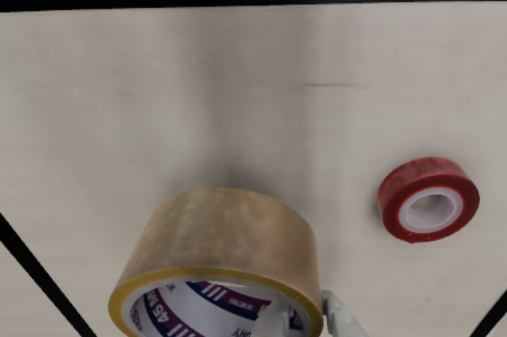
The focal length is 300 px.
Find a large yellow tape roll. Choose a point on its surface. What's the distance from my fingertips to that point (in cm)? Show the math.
Where the fingertips would meet: at (288, 293), depth ≈ 15.2 cm
Large yellow tape roll: at (175, 249), depth ≈ 11.4 cm
Ahead = object depth - fingertip depth = 11.4 - 15.2 = -3.8 cm
Right of the fingertips ≈ -4.2 cm
Down from the fingertips ≈ -2.9 cm
Distance = √(ahead² + right² + down²) = √((-3.8)² + (-4.2)² + (-2.9)²) = 6.4 cm
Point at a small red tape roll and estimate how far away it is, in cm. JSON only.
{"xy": [438, 172], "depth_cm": 16.7}
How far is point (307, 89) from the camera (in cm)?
15.7
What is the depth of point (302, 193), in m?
0.200
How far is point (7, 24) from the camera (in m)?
0.141
